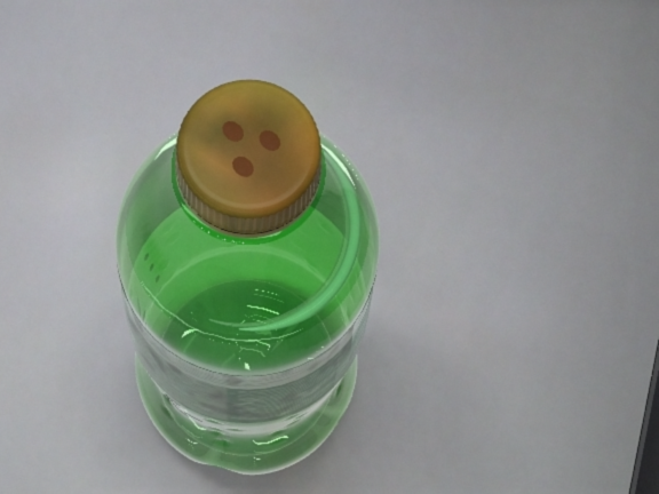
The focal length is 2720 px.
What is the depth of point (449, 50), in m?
0.818
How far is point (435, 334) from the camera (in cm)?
79.7
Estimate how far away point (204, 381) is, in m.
0.649
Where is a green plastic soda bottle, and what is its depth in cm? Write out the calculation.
Location: (260, 371)
Opposite edges: (122, 300), (370, 304)
Span in pixels = sqrt((370 - 122)**2 + (304 - 300)**2) = 248 px
Actual span ~ 5.7 cm
Depth = focal length * actual span / span in pixels = 2720 * 5.7 / 248 = 62.5 cm
